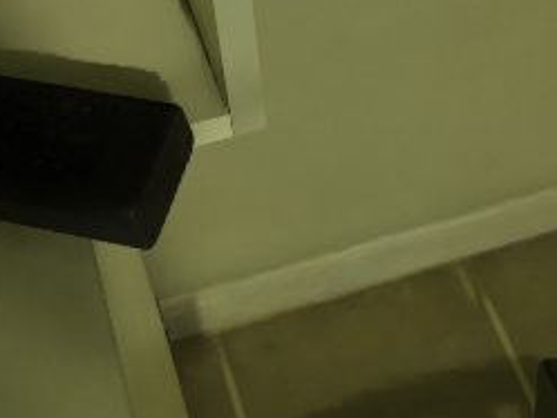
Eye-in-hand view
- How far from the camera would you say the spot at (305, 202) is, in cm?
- 117.4 cm
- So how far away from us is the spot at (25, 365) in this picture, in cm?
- 37.0 cm
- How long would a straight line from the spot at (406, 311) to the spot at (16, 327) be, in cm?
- 94.5 cm
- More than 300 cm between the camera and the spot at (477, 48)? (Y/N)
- N
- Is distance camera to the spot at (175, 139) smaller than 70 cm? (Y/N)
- Y
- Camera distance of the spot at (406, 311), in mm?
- 1289 mm
